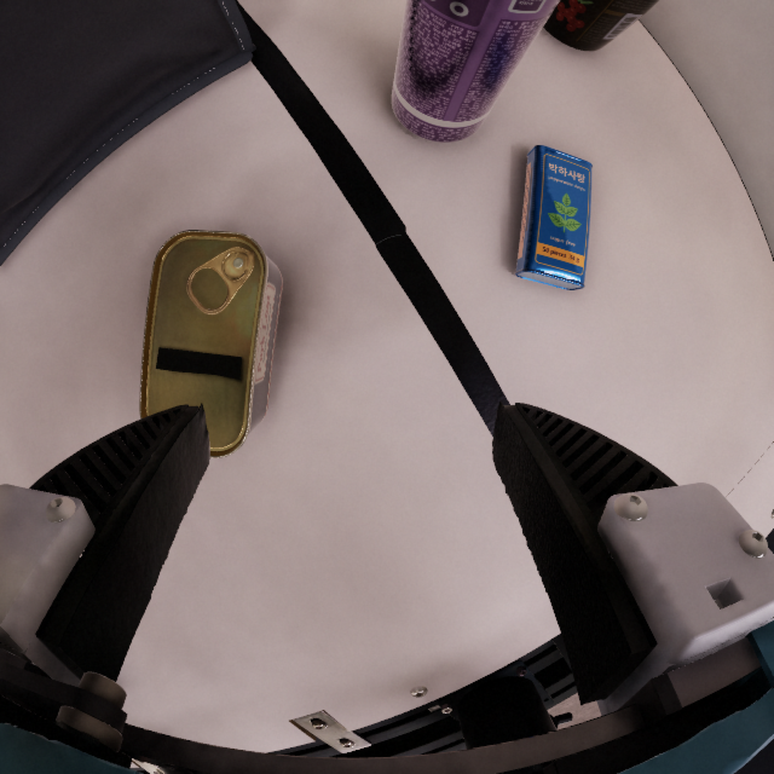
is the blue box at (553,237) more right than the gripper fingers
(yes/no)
yes
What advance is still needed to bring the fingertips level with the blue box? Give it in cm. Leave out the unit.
9.1
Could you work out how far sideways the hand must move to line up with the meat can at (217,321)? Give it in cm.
5.9 to the left
